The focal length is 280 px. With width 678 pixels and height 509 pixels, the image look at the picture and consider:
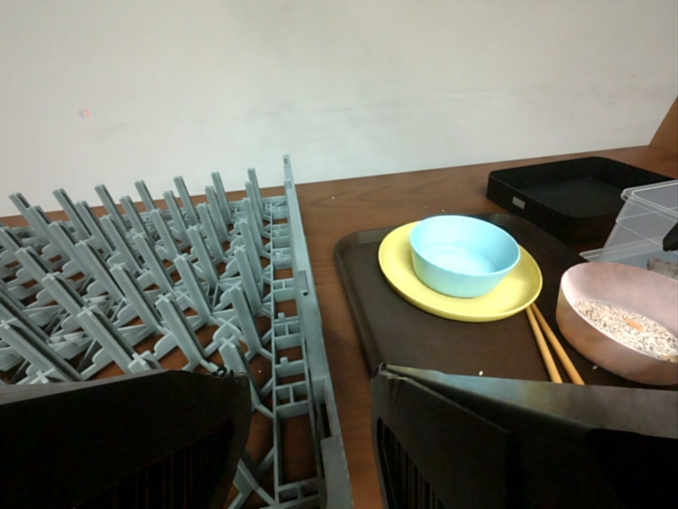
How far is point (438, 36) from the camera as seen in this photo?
0.51 meters

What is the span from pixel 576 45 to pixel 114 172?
3.071 ft

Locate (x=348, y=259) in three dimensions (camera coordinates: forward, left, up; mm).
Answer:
(394, -13, -6)

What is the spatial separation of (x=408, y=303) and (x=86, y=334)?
342mm

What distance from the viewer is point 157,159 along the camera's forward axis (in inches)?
21.29

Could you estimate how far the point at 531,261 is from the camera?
13.52 inches

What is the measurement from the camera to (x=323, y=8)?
1.505 ft

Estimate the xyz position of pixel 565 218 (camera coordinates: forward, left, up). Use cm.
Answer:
(38.7, -30.9, 4.9)

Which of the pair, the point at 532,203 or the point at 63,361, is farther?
the point at 532,203

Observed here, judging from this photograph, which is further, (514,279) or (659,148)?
(659,148)

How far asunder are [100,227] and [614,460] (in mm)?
507

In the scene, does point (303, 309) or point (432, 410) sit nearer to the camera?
point (432, 410)

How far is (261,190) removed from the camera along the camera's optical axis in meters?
0.60

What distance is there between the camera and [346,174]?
63.1 centimetres

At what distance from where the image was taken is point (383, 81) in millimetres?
537

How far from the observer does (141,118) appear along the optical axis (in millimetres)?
498

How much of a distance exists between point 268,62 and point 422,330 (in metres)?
0.49
